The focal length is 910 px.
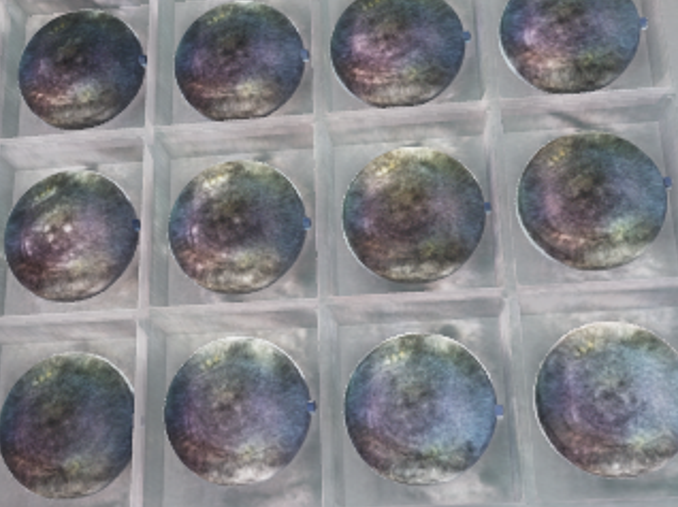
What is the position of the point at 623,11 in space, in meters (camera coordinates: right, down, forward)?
(0.092, -0.078, 0.303)

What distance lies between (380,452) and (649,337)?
8.5 centimetres

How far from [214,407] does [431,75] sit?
0.13 meters

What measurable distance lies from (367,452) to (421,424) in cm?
1.7

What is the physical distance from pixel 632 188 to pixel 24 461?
0.20 m

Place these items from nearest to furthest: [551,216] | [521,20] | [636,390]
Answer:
[636,390] < [551,216] < [521,20]

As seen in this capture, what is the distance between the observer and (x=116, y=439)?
0.27 metres

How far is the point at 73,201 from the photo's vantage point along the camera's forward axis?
0.30 m

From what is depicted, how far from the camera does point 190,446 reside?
26.7cm

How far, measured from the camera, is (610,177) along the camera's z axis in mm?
282

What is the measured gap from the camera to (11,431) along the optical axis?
10.80 inches

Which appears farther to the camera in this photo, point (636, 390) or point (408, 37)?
point (408, 37)

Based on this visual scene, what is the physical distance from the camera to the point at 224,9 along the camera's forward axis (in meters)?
0.32

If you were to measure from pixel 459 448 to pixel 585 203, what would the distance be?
0.08m

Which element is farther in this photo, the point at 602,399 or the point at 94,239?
the point at 94,239

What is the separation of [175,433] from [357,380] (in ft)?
0.19

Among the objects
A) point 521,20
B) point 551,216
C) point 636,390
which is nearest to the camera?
point 636,390

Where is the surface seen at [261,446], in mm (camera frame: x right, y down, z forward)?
(-23, 57, 265)

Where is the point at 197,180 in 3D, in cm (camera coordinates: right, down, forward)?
(-4.6, -2.4, 29.8)

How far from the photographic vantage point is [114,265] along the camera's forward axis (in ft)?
0.95

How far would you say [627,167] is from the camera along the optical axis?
0.28m

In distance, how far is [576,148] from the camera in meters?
0.29

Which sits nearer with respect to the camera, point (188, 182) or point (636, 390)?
point (636, 390)
